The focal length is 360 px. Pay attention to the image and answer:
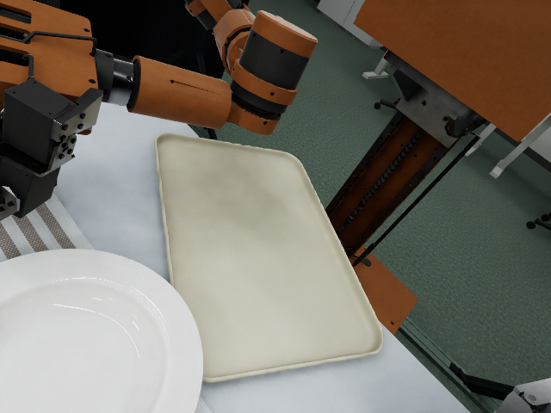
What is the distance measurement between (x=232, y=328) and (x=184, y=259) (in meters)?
0.100

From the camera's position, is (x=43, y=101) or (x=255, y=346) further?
(x=255, y=346)

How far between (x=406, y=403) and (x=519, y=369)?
1507 mm

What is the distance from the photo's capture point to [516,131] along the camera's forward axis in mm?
464

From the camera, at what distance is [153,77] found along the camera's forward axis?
12.20 inches

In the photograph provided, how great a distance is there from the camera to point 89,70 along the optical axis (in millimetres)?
278

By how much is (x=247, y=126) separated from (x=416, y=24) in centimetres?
30.9

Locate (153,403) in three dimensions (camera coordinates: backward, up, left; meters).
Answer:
(-0.290, -0.160, 0.099)

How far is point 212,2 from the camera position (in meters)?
0.532

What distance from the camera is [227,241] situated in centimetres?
47.3

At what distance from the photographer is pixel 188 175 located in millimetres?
531

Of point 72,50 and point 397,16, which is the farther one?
point 397,16

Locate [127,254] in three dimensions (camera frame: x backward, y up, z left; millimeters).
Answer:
(-405, -54, 167)

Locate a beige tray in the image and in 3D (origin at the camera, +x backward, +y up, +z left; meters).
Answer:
[268,265], at (-0.473, -0.078, 0.010)

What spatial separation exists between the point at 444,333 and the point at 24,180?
5.352ft

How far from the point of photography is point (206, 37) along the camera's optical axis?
1572mm

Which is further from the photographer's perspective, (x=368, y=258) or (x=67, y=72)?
(x=368, y=258)

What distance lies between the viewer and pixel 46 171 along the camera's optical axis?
0.776 ft
